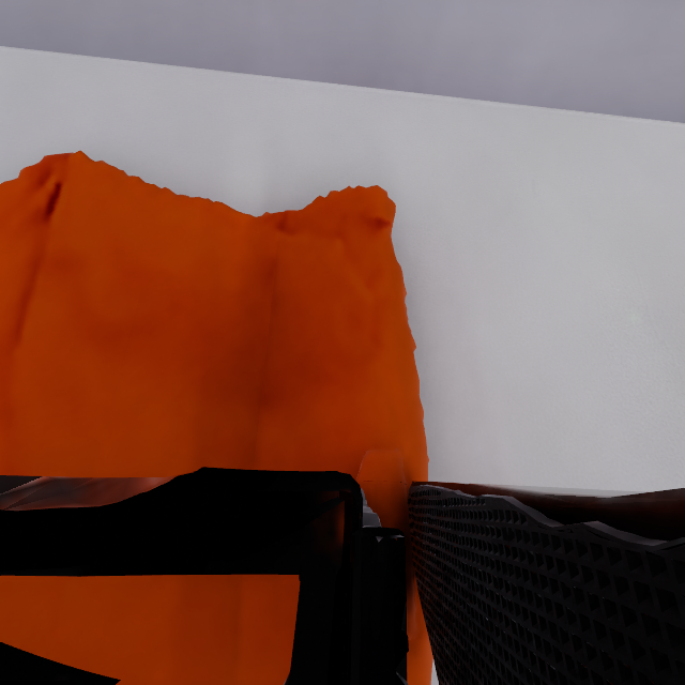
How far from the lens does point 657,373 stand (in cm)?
17.5

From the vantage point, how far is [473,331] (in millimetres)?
172

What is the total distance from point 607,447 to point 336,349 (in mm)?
127

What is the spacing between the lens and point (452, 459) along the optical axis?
0.145 m

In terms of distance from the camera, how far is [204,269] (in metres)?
0.134

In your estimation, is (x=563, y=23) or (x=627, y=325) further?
(x=563, y=23)

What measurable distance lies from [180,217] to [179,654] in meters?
0.136

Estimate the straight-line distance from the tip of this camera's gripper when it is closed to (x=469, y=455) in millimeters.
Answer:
81

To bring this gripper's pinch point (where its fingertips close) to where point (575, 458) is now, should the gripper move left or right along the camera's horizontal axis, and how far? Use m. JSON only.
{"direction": "right", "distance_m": 0.087}

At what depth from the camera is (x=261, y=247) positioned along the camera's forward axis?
0.140 meters

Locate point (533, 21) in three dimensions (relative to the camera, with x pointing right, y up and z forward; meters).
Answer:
(0.116, 0.195, 0.224)

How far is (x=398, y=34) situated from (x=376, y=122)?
0.058m

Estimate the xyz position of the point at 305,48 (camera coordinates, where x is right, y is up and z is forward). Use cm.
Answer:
(-2.3, 18.6, 23.4)

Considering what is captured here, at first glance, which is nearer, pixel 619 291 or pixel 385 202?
pixel 385 202

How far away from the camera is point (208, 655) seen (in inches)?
3.42

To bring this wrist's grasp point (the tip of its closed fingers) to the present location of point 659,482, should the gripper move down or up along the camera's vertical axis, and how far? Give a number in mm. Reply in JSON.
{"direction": "down", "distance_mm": 30}

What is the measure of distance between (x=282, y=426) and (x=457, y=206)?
0.162 meters

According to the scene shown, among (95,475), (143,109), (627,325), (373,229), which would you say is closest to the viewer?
(95,475)

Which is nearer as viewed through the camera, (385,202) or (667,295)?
(385,202)

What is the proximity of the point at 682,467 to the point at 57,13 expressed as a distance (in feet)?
1.306

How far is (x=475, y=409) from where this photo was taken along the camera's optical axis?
0.155 metres

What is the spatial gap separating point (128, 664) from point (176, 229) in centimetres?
13.0

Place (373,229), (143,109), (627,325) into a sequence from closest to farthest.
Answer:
(373,229), (627,325), (143,109)

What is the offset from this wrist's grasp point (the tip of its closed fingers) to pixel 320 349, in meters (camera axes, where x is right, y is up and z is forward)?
(-0.015, 0.026, 0.038)

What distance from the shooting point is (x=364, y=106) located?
231mm

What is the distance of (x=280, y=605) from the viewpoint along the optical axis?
0.086m

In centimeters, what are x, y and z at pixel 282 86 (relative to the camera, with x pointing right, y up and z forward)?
(-3.8, 15.9, 22.9)
